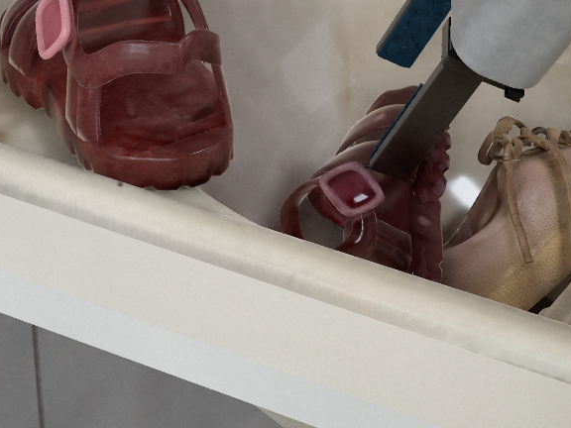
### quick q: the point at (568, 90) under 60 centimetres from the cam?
no

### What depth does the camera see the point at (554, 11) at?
approximately 80.3 centimetres

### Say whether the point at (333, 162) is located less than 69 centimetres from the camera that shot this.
no

